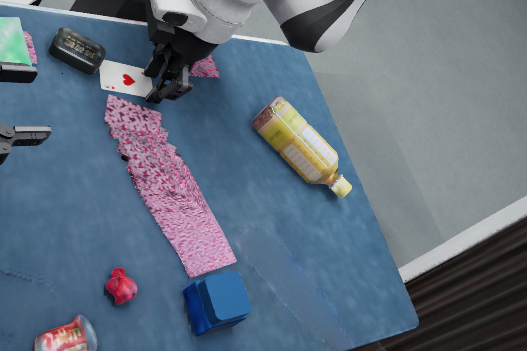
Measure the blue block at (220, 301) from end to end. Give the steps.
Actual size ≈ 7.8 cm
Opposite edges: (189, 311), (246, 293)
Apparent size = √((246 - 189)² + (311 - 293)²) = 60 px
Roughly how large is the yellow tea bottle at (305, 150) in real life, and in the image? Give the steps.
Actual size ≈ 18.1 cm
Opposite edges: (264, 108), (336, 183)
Apparent size = √((336 - 264)² + (183 - 108)²) = 104 px
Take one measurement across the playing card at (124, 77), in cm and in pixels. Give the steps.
Actual size ≈ 8.5 cm
Opposite edges: (100, 73), (151, 83)
Apparent size = √((151 - 100)² + (83 - 73)²) = 52 px
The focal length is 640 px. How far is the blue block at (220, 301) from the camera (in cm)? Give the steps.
Distance = focal length · actual size / apparent size = 640 · 7.8 / 60 = 83.2 cm
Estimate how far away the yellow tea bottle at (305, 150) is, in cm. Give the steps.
Distance = focal length · actual size / apparent size = 640 · 18.1 / 104 = 111.4 cm
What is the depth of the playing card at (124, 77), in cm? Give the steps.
Distance = focal length · actual size / apparent size = 640 · 8.5 / 52 = 104.6 cm
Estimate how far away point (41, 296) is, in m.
0.731
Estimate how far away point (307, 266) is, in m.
1.007
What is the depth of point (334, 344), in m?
0.954
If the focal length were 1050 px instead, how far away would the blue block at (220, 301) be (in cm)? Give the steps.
Distance = focal length · actual size / apparent size = 1050 · 7.8 / 60 = 136.5 cm
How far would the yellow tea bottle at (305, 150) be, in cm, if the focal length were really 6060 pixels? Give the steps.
Distance = focal length · actual size / apparent size = 6060 · 18.1 / 104 = 1054.7 cm
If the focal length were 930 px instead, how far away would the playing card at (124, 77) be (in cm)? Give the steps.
Distance = focal length · actual size / apparent size = 930 · 8.5 / 52 = 152.0 cm
